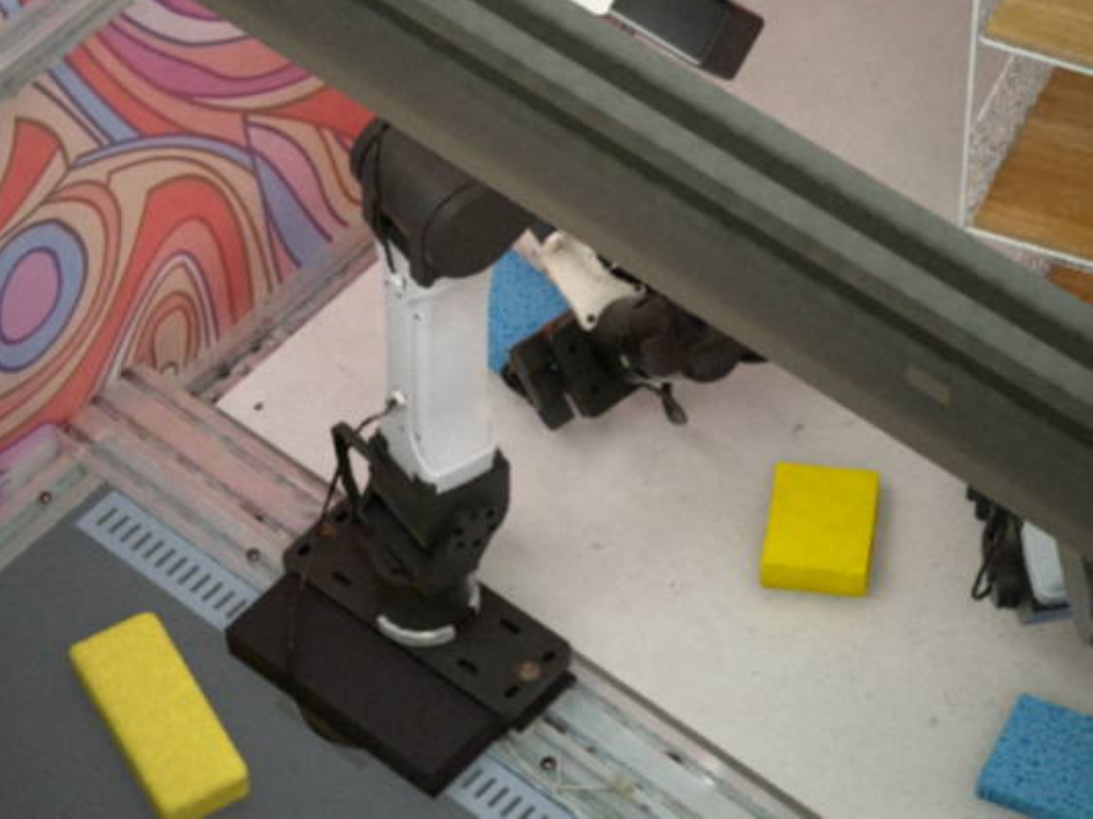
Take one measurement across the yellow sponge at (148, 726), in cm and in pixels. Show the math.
Physical span: about 6.3 cm
Edges: (117, 745), (203, 695)
Span in the image = sqrt((203 - 117)^2 + (745 - 695)^2) = 99 px
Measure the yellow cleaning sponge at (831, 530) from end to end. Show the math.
Physical span: about 6.9 cm
Edges: (767, 523), (874, 535)
Span in the image = sqrt((874 - 767)^2 + (535 - 523)^2) = 108 px
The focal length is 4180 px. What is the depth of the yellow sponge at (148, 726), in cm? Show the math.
Distance from the camera = focal length * physical span / span in the image = 4180 * 6.3 / 99 = 266.0 cm
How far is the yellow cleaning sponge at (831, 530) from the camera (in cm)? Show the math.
Distance from the camera = focal length * physical span / span in the image = 4180 * 6.9 / 108 = 267.1 cm
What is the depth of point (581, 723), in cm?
265.7
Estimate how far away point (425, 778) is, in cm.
261.2
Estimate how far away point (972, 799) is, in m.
2.59
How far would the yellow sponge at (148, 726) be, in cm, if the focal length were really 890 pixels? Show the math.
Distance from the camera = focal length * physical span / span in the image = 890 * 6.3 / 99 = 56.6 cm
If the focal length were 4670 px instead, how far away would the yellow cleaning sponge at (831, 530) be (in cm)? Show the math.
Distance from the camera = focal length * physical span / span in the image = 4670 * 6.9 / 108 = 298.4 cm
